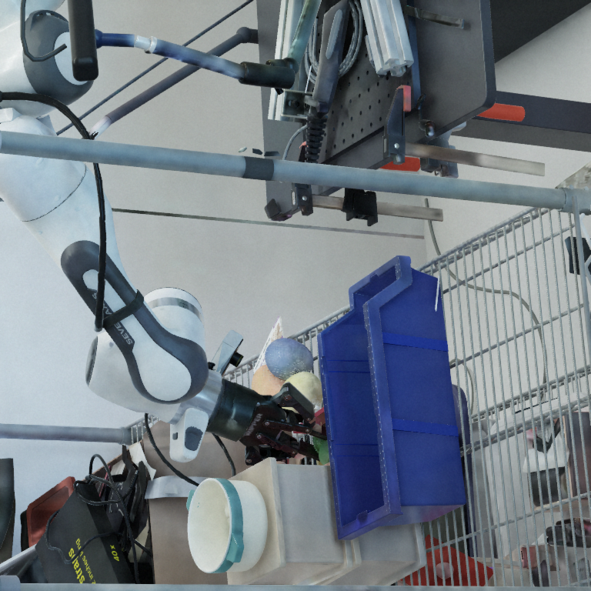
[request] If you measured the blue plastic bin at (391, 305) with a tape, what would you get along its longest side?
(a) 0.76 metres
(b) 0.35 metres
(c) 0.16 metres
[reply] (b) 0.35 metres
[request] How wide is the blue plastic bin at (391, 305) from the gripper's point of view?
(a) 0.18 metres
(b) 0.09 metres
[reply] (a) 0.18 metres
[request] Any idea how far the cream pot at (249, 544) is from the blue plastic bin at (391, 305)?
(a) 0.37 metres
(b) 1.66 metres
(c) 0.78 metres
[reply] (a) 0.37 metres
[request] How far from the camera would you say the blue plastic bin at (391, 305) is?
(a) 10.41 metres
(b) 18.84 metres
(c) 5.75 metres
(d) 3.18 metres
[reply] (d) 3.18 metres
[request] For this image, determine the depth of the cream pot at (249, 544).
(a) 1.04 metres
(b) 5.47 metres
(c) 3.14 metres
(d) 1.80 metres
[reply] (c) 3.14 metres
